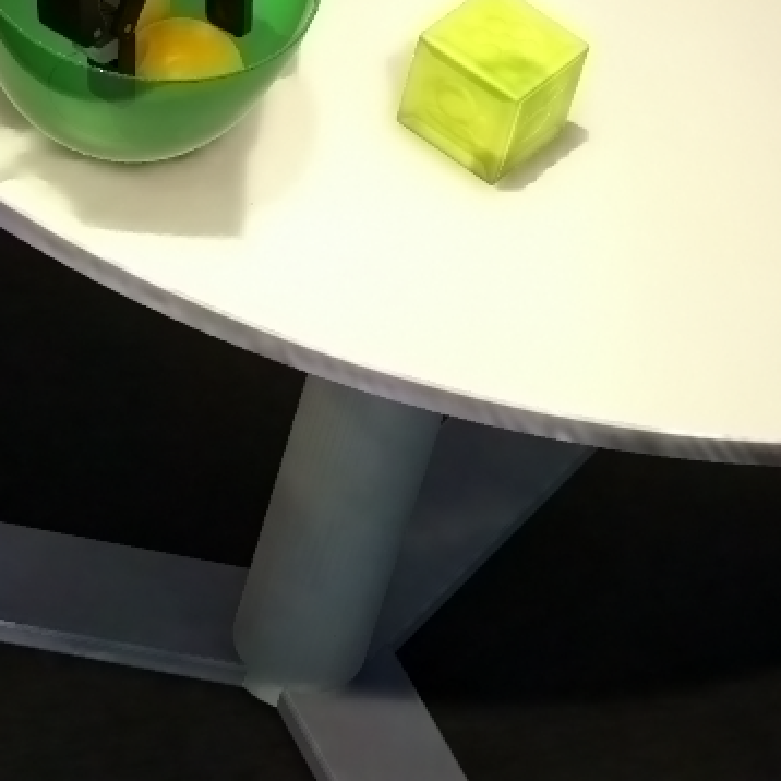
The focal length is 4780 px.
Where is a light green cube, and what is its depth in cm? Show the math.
Location: (515, 81)
Edge pixels: (443, 152), (540, 11)
Size in the image = √((540 − 443)² + (152 − 11)²) = 171 px
Physical size ≈ 7.4 cm
Distance = focal length × physical size ÷ size in the image = 4780 × 7.4 ÷ 171 = 206.9 cm
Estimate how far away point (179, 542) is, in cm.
288.9
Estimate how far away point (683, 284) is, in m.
2.037
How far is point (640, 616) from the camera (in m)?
2.903
